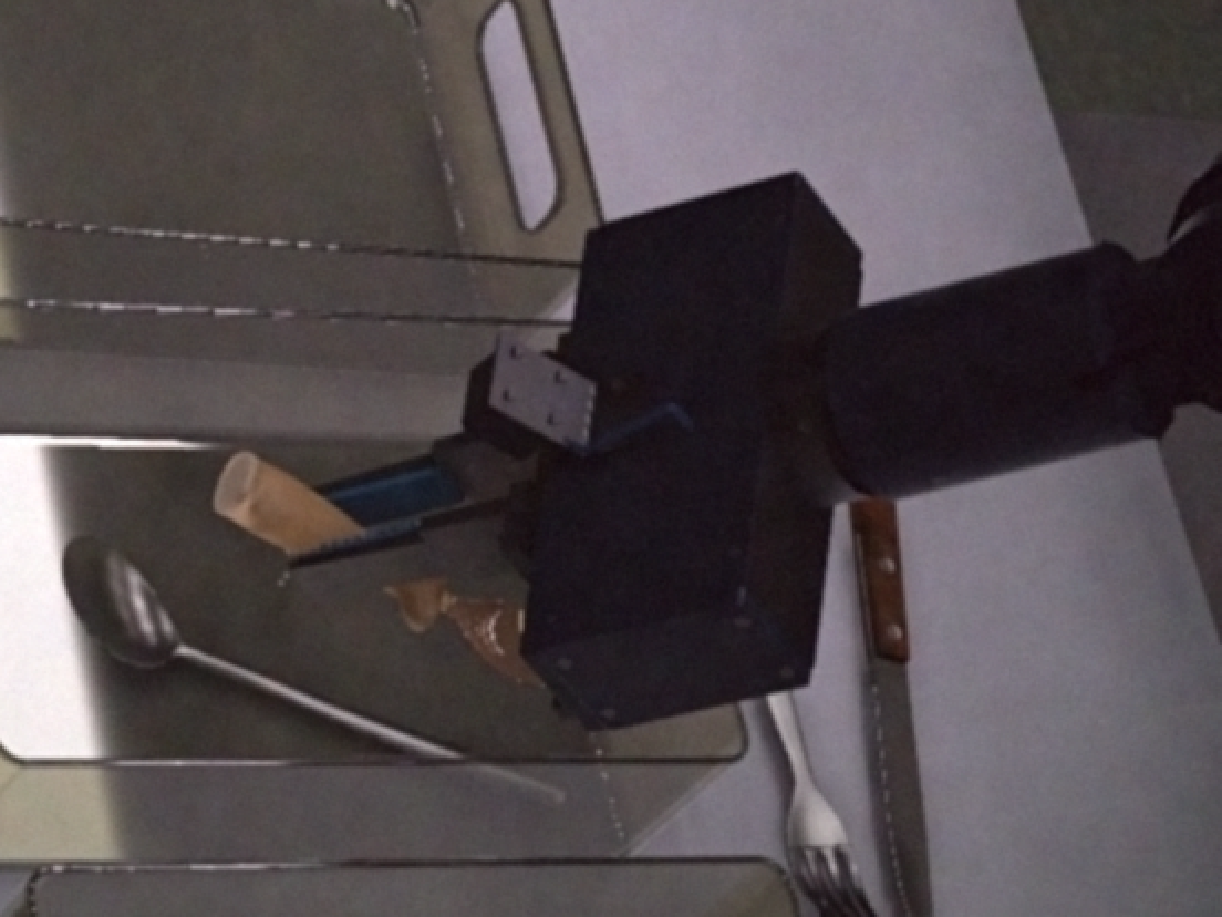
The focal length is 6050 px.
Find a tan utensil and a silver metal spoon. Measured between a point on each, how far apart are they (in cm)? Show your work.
Tan utensil: at (264, 486), depth ~ 181.6 cm
Silver metal spoon: at (96, 583), depth ~ 184.2 cm
Gap in the image plane ~ 6.0 cm
Depth gap = 184.2 - 181.6 = 2.6 cm
Total distance = sqrt(gap in the image plane**2 + depth gap**2) = sqrt(6.0**2 + 2.6**2) = 6.5 cm
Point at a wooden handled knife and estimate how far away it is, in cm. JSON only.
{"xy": [884, 557], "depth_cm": 199.8}
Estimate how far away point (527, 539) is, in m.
1.762
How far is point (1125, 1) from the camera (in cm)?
314.7
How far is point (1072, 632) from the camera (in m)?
2.032
